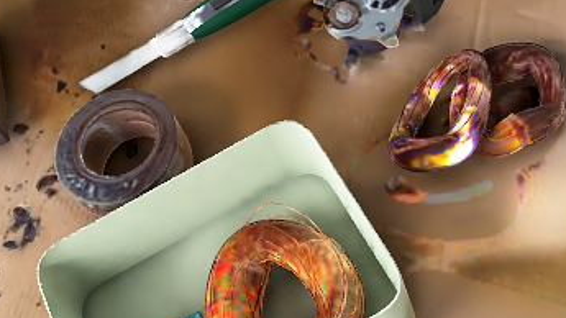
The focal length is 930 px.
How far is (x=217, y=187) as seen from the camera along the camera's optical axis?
0.565 meters

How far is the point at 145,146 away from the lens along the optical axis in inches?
25.05

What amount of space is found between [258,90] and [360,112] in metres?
0.073

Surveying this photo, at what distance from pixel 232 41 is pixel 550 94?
8.64 inches

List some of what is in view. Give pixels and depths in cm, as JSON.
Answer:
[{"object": "green handled knife", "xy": [227, 4], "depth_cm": 66.3}, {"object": "small metal component", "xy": [379, 12], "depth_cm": 62.1}, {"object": "thick grayish-brown ring", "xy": [110, 130], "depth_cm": 62.6}, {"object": "orange copper wire coil", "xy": [228, 299], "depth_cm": 53.1}]

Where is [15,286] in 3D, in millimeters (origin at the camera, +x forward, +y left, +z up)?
(605, 176, -84)

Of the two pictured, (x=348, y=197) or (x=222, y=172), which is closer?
(x=348, y=197)

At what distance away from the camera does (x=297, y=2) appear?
2.192 ft

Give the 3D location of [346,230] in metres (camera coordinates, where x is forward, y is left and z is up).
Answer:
(0.572, -0.038, -0.043)

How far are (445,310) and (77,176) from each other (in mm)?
239

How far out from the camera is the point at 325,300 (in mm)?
526

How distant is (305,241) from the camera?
53.7 centimetres

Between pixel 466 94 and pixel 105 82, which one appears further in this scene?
pixel 105 82

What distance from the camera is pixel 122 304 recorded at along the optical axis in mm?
579

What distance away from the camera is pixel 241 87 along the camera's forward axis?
643mm

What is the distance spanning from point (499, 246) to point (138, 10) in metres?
0.319

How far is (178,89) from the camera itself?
65.4cm

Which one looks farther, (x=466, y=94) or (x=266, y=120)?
(x=266, y=120)
